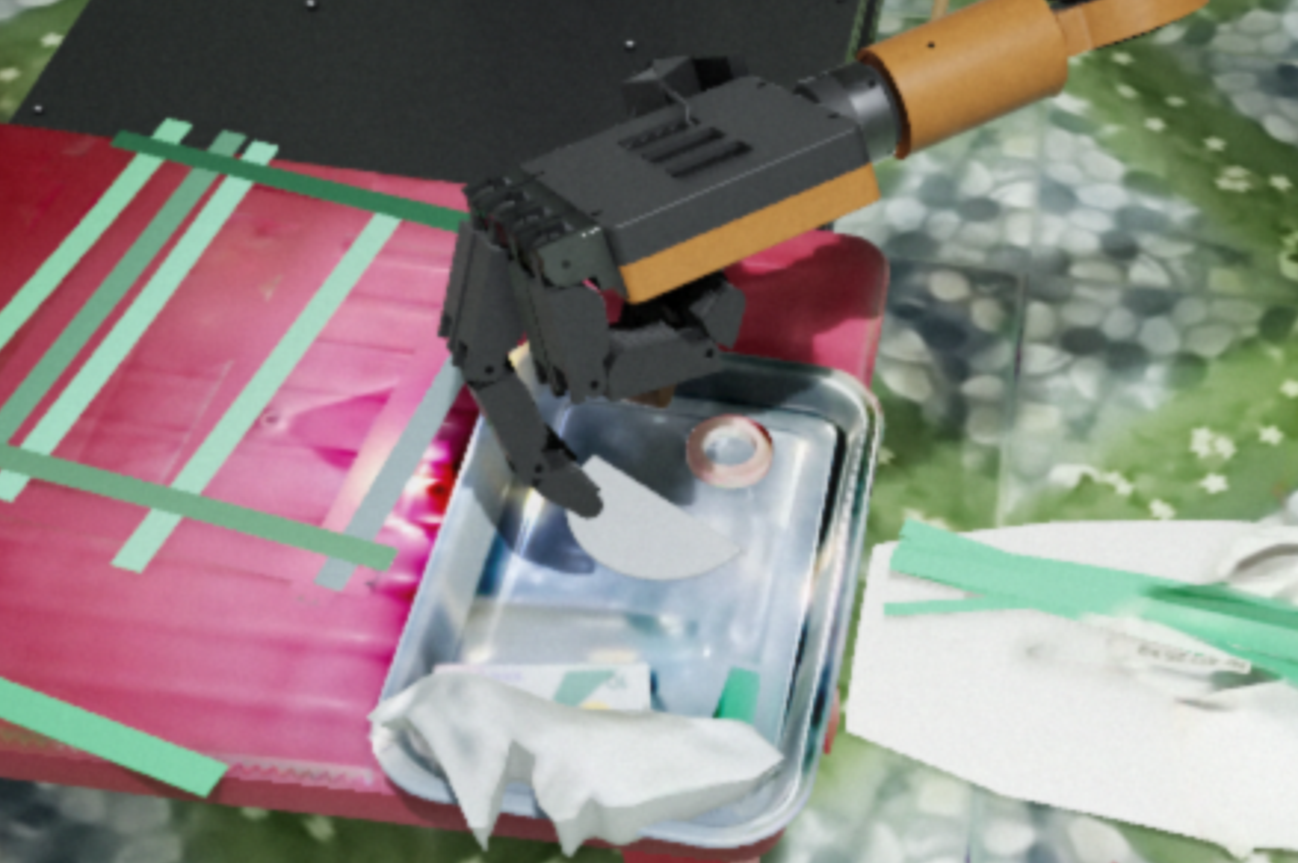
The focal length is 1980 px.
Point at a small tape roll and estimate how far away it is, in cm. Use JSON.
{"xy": [764, 456], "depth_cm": 103.2}
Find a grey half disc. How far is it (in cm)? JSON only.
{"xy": [657, 536], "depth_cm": 100.3}
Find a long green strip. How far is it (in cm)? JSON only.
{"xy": [57, 722], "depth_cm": 91.4}
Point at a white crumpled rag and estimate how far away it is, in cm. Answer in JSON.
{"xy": [551, 746], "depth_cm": 86.4}
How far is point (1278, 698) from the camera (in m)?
1.51
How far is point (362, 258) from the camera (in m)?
1.12
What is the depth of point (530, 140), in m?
1.33
